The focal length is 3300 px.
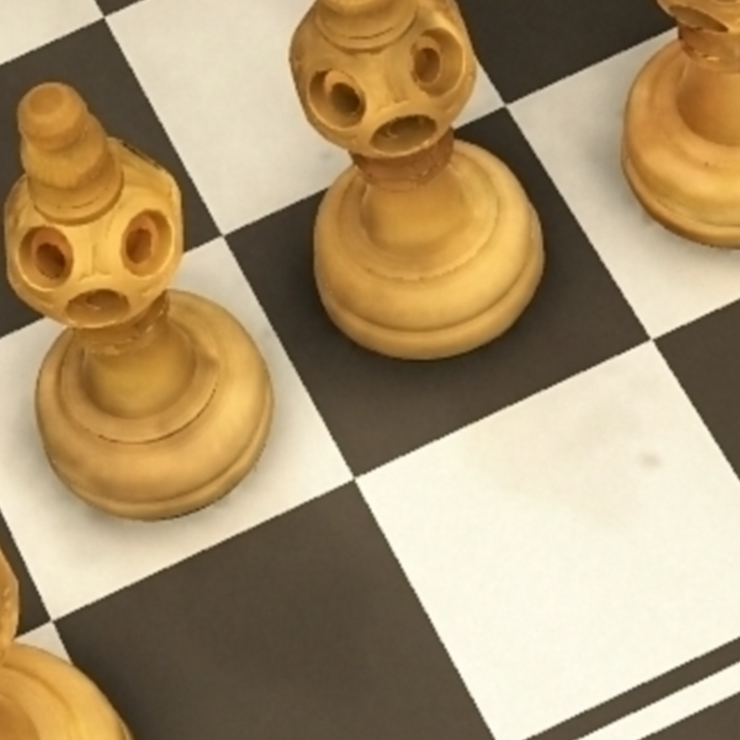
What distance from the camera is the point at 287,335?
1.327ft

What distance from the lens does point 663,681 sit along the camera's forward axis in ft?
1.23

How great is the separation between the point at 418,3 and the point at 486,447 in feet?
0.19

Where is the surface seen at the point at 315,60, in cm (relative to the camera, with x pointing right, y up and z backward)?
(-0.6, 3.4, -36.3)

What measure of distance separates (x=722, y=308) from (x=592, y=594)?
4.1 cm

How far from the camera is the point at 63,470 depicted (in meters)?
0.39

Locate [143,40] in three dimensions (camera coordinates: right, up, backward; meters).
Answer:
(-0.030, 0.043, -0.431)

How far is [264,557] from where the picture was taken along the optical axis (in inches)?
15.33

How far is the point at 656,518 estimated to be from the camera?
15.16 inches

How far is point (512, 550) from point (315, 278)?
0.151ft

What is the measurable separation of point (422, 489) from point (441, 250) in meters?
0.03

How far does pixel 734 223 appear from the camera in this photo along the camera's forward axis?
1.304 ft

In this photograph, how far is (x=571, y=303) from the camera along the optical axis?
0.40 m

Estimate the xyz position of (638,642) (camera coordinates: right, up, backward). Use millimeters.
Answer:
(30, -31, -377)

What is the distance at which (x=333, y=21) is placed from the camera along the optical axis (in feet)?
1.18

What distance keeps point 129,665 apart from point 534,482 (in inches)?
2.06

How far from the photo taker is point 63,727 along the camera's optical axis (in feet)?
1.21

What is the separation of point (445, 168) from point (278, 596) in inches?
2.11
